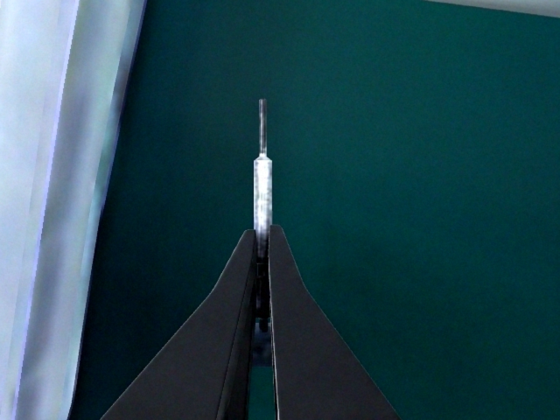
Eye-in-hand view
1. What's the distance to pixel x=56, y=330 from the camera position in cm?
Approximately 20.3 cm.
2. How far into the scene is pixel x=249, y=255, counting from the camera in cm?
Approximately 11.8 cm.
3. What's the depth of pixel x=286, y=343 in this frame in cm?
Approximately 8.3 cm.
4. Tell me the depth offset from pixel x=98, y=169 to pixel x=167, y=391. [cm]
Approximately -11.7 cm.
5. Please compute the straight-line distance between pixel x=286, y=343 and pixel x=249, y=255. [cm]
Approximately 3.9 cm.
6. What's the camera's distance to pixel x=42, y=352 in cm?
Approximately 20.1 cm.
